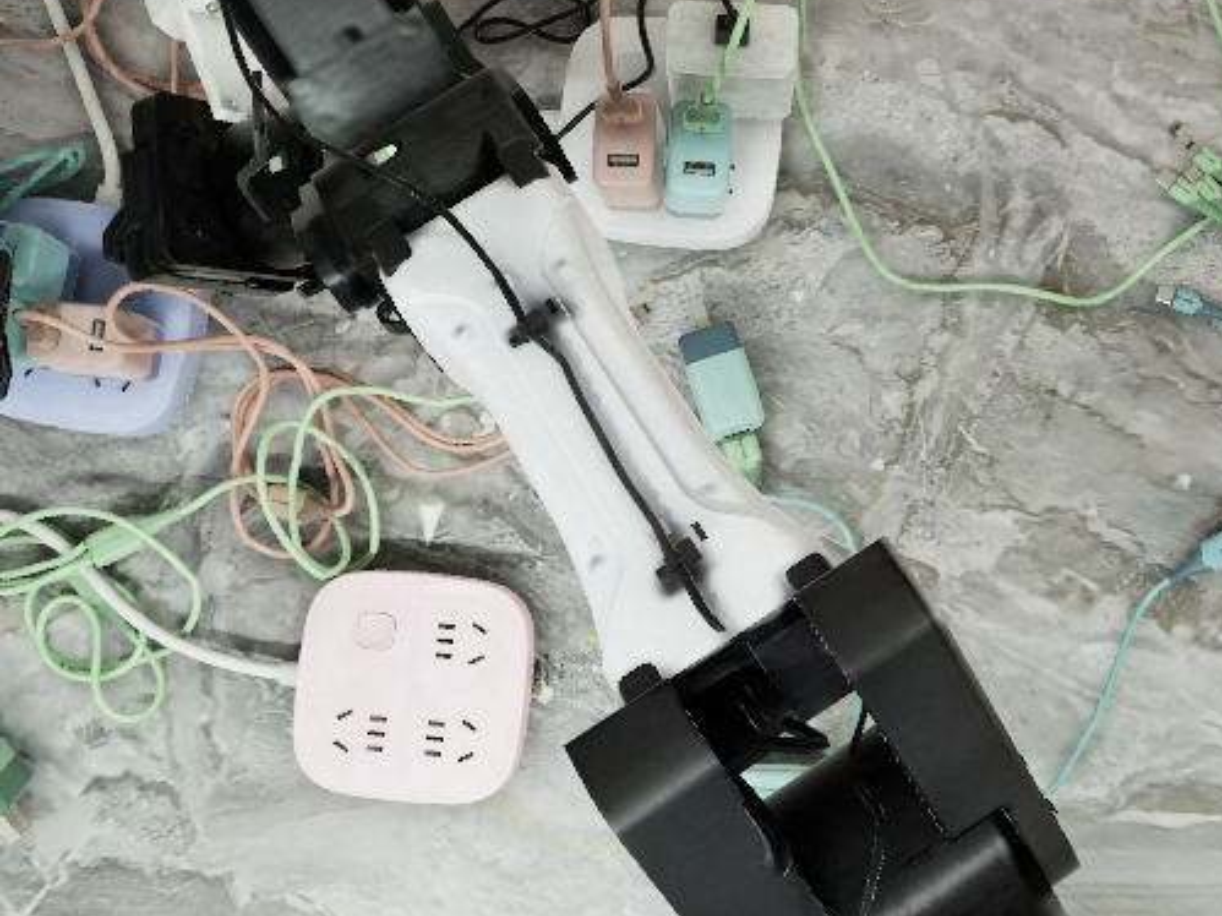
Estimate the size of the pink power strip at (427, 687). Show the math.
Real size ≈ 11.1 cm
Edges: (279, 674), (531, 697)
Apparent size = √((531 - 279)² + (697 - 674)²) = 253 px
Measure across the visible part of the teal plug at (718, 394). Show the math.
Real size ≈ 2.7 cm
Edges: (695, 402), (753, 382)
Apparent size = √((753 - 695)² + (402 - 382)²) = 61 px
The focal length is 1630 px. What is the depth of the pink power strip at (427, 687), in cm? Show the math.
Depth = focal length × real size / apparent size = 1630 × 11.1 / 253 = 71.5 cm
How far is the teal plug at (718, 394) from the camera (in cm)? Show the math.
Depth = focal length × real size / apparent size = 1630 × 2.7 / 61 = 72.1 cm
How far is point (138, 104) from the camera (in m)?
0.600
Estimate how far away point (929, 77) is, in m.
0.763
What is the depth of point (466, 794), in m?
0.705
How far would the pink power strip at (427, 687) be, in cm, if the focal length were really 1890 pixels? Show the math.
Depth = focal length × real size / apparent size = 1890 × 11.1 / 253 = 82.9 cm
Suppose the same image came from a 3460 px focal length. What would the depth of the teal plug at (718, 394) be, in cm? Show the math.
Depth = focal length × real size / apparent size = 3460 × 2.7 / 61 = 153.1 cm
